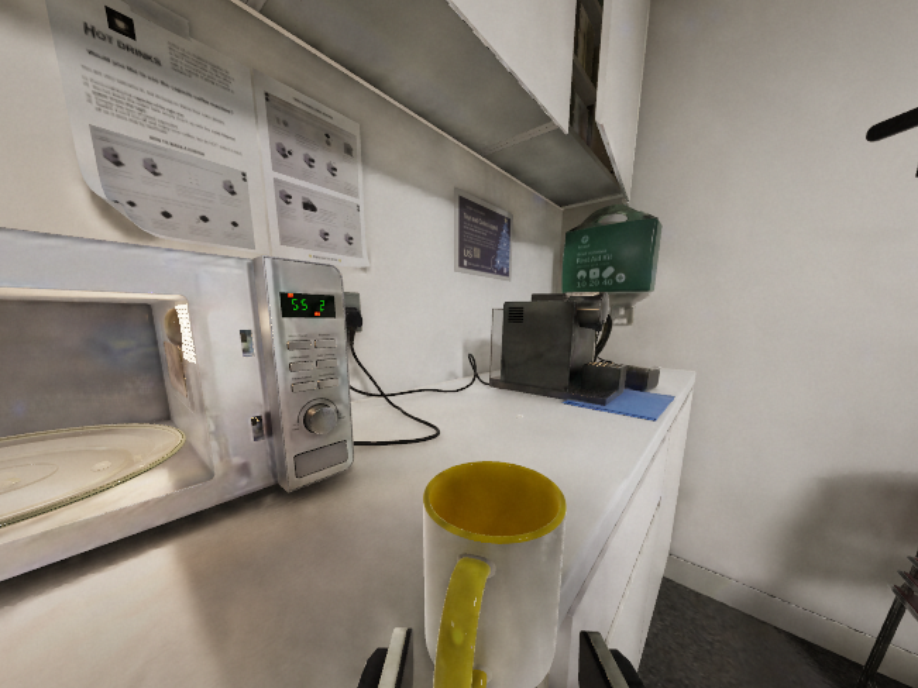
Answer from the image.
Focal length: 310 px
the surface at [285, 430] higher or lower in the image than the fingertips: higher
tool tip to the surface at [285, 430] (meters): 0.29
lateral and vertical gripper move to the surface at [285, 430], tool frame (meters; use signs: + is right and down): -0.20, -0.04
